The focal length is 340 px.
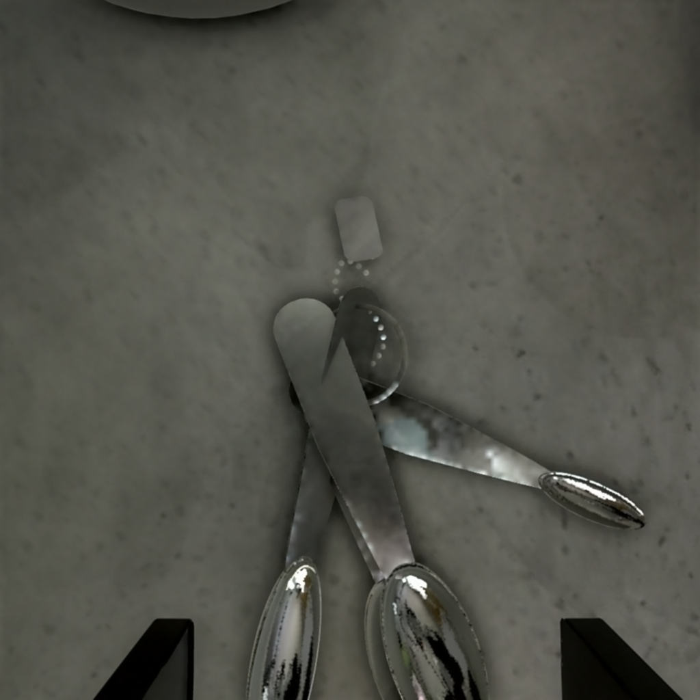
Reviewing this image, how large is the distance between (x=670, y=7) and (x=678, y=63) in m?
0.018

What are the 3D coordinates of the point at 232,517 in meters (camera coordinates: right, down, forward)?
(-0.035, 0.050, 0.103)

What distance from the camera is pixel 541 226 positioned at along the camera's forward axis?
0.349 ft

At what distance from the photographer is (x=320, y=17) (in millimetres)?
107

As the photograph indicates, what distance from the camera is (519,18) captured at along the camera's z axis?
4.26 inches

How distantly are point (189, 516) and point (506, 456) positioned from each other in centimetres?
9.6

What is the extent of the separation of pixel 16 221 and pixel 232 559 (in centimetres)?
12.2

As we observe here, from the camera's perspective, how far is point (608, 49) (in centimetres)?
10.8

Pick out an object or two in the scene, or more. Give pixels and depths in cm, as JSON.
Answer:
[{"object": "metal utensils", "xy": [422, 655], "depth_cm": 9.8}]

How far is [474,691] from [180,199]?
165 mm

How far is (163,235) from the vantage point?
10.5 centimetres

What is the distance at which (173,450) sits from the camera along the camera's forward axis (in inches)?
4.06

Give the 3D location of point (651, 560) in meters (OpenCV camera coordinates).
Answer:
(0.092, 0.064, 0.104)

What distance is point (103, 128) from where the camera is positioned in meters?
0.105

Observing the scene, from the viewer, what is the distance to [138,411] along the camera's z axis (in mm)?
103
